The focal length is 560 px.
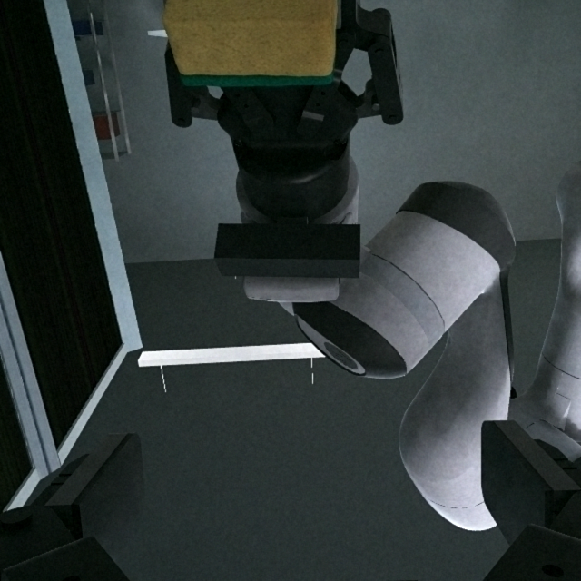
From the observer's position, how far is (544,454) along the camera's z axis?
115 millimetres

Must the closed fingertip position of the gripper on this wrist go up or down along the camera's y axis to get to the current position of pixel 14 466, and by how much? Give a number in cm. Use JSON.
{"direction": "down", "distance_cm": 32.6}

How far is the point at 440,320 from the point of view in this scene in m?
0.42

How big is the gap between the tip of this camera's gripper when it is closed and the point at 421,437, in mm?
450

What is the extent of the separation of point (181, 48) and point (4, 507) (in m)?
1.19

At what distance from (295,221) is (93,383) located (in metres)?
1.30

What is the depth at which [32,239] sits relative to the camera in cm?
123.3

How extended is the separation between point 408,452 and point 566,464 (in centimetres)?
48.1

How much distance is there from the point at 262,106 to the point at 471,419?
376mm

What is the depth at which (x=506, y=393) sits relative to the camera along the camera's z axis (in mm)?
550

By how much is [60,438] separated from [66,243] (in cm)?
47.5

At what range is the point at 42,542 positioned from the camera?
0.09m

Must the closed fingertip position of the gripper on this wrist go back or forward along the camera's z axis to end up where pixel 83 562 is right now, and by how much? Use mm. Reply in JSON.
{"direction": "back", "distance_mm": 70}

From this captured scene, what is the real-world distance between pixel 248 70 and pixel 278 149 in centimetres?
12.1

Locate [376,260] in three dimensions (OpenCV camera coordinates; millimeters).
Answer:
(65, -22, 424)

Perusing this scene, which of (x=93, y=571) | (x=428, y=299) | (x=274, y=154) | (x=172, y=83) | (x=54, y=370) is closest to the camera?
(x=93, y=571)

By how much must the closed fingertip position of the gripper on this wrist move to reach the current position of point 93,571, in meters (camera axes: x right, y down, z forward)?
(-0.031, -0.005, -0.072)

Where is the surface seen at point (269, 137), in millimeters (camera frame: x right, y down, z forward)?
(-13, -93, 341)

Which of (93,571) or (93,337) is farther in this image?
(93,337)

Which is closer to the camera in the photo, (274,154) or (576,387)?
(274,154)

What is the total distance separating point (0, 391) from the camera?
112.9cm

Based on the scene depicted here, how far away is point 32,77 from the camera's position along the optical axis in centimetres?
128.3

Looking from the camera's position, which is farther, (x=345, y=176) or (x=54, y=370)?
(x=54, y=370)

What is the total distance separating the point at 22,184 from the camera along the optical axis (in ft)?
3.95

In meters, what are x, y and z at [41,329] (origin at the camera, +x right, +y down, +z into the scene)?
(-0.558, 0.088, 1.249)

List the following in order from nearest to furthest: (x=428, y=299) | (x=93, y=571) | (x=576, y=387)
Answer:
(x=93, y=571) → (x=428, y=299) → (x=576, y=387)

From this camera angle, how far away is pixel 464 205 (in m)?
0.43
